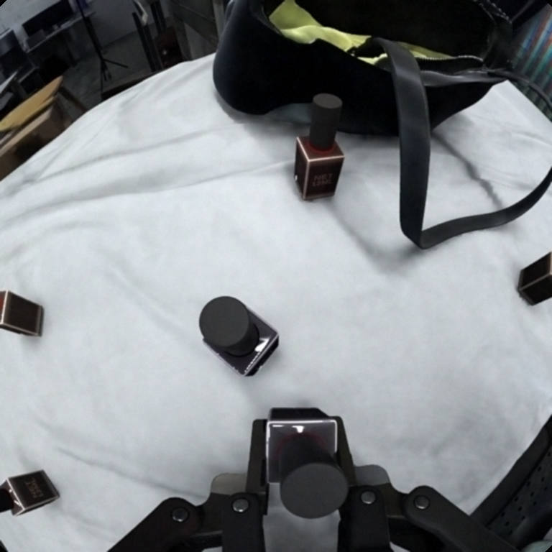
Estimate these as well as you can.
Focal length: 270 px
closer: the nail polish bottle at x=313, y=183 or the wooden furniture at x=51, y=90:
The nail polish bottle.
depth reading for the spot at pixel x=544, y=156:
0.252 meters.
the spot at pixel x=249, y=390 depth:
0.149 meters.
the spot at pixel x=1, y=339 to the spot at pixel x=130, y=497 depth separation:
0.034 meters.
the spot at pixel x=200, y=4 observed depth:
0.654 meters.
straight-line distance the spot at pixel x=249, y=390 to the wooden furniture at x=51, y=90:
1.810 meters.
